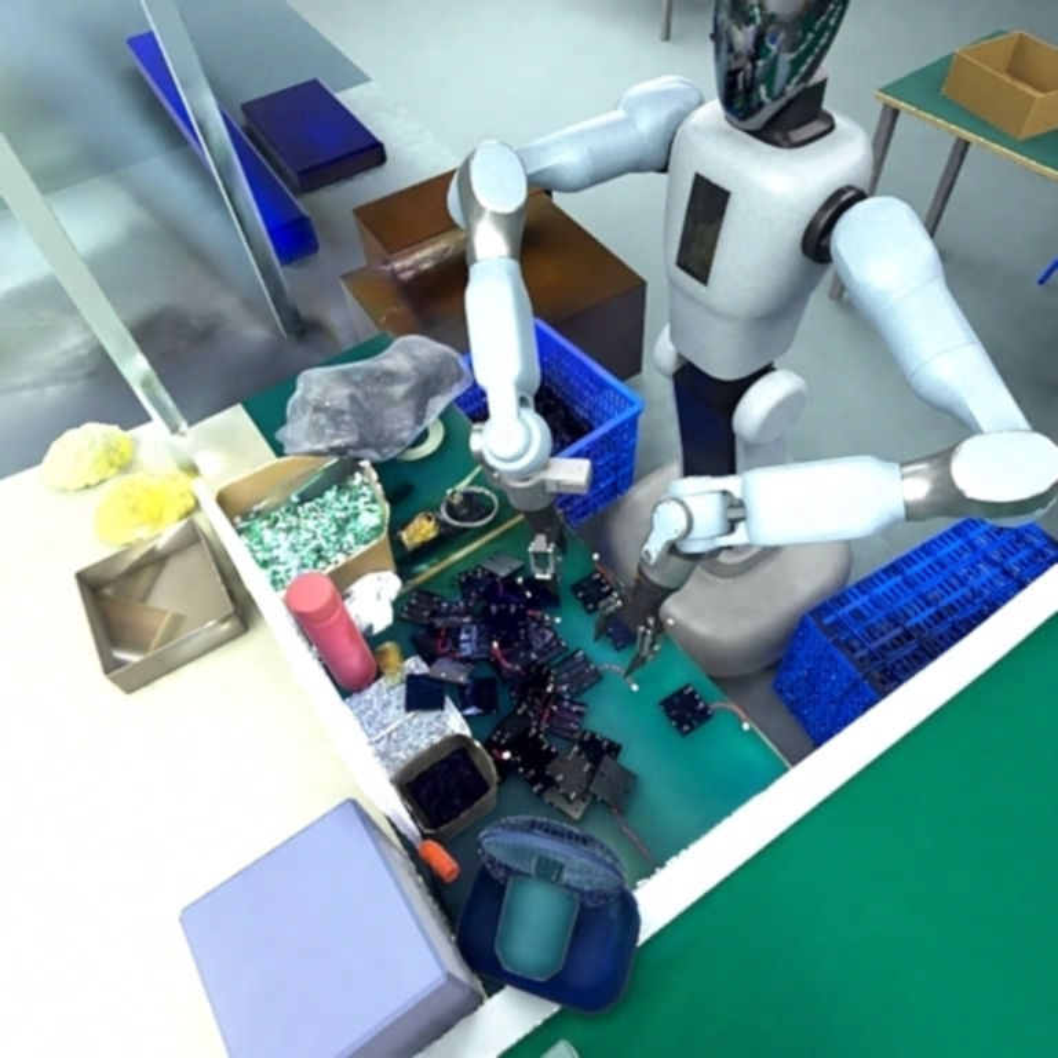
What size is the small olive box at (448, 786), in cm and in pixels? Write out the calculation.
Real span: about 13.3 cm
Edge pixels: (410, 812), (490, 759)
Apparent span = sqrt((490 - 410)^2 + (812 - 759)^2) = 96 px
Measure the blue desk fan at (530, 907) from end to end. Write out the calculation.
Real span: about 22.5 cm
Edge pixels: (468, 892), (639, 934)
Apparent span = sqrt((639 - 468)^2 + (934 - 892)^2) = 176 px
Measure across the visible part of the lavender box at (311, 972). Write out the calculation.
Real span: about 26.3 cm
Edge pixels: (220, 1034), (428, 895)
Apparent span = sqrt((428 - 220)^2 + (1034 - 895)^2) = 250 px
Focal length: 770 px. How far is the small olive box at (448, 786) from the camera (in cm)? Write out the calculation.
Depth = focal length * real span / apparent span = 770 * 13.3 / 96 = 106.7 cm
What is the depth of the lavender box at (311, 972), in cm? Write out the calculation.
Depth = focal length * real span / apparent span = 770 * 26.3 / 250 = 81.0 cm
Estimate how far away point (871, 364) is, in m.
2.602
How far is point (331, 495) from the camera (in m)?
1.433
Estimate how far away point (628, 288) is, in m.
2.341
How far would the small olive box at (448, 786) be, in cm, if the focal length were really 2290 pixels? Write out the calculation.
Depth = focal length * real span / apparent span = 2290 * 13.3 / 96 = 317.3 cm
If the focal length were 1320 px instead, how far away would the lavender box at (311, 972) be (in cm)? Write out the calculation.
Depth = focal length * real span / apparent span = 1320 * 26.3 / 250 = 138.9 cm
